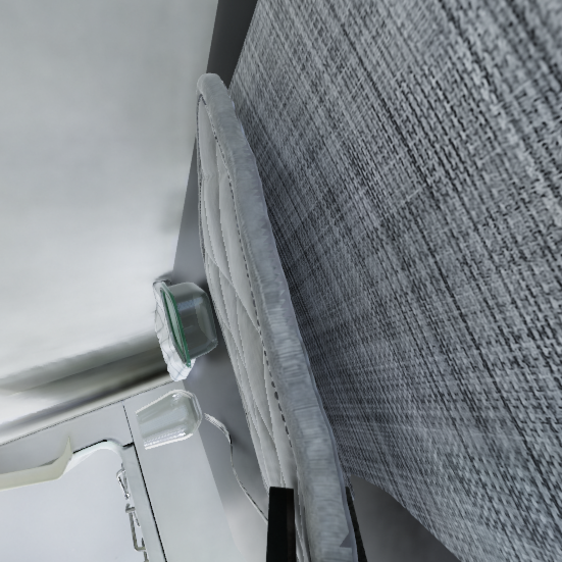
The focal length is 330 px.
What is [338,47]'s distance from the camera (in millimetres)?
118

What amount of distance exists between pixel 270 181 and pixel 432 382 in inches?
4.82

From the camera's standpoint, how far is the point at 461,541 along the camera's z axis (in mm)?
123

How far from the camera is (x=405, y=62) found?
9.8 centimetres

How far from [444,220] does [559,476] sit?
74mm

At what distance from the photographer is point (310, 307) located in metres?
0.18

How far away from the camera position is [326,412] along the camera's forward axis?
0.622 ft

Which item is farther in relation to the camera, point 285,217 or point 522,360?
point 285,217

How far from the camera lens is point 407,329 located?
0.12 meters

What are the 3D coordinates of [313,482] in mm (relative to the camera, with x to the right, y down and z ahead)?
(7, 45, 73)

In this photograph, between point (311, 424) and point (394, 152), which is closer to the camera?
point (311, 424)

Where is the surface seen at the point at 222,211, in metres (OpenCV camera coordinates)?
(-0.023, -0.027, 0.132)

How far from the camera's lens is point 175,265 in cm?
47.5

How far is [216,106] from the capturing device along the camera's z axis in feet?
0.42

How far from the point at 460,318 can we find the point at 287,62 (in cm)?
12.2

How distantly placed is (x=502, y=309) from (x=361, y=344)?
0.06 metres

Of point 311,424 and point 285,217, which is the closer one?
point 311,424
